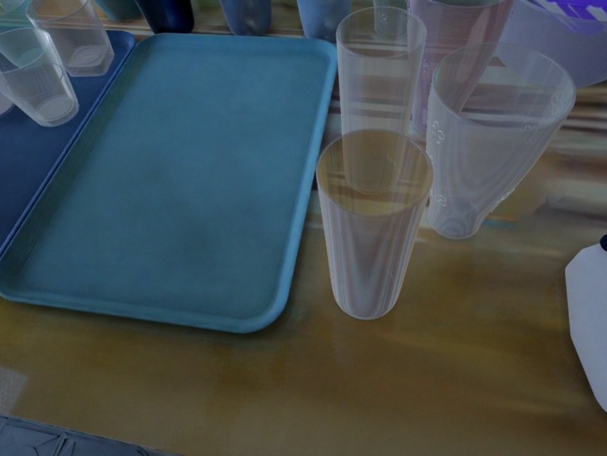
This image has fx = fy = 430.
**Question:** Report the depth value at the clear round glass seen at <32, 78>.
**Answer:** 43.1 cm or so.

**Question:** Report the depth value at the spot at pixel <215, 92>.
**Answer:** 49.9 cm or so.

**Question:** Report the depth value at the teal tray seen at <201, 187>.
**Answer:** 42.2 cm or so.

